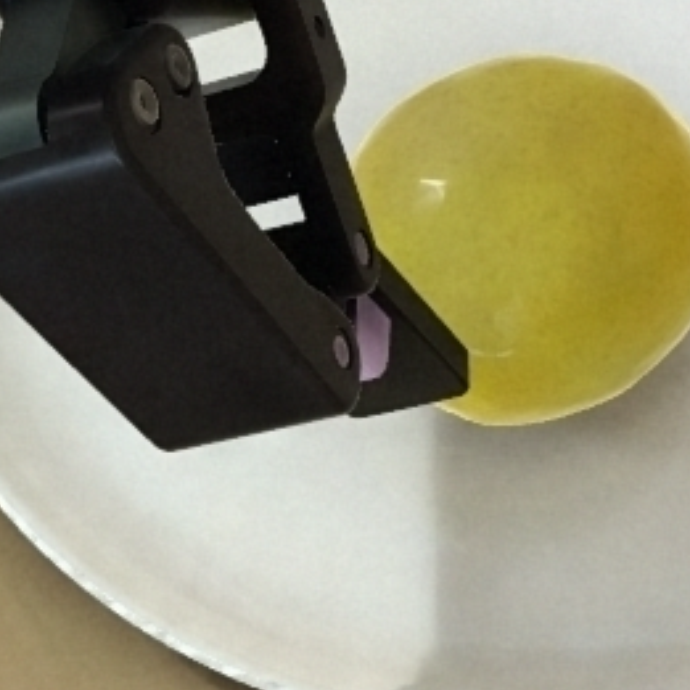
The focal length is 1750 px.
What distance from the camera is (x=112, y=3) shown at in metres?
0.204

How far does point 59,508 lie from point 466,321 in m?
0.089

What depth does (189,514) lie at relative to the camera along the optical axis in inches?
13.41

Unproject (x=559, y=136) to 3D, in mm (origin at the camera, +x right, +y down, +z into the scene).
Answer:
(37, -36, 301)

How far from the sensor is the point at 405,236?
30.3cm

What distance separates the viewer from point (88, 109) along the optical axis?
0.593 feet

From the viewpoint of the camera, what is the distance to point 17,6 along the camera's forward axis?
0.654ft

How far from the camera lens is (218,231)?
19.5 centimetres

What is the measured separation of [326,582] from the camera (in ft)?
1.090

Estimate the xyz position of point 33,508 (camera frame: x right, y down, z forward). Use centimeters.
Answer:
(-5.7, 3.0, 32.9)

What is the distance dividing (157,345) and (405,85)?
0.190 metres

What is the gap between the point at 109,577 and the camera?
32.2 cm

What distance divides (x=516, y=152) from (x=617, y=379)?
0.150 feet

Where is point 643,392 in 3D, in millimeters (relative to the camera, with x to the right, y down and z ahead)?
(59, 10, 346)

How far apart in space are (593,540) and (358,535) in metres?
0.045

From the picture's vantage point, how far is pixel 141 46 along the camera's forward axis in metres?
0.189
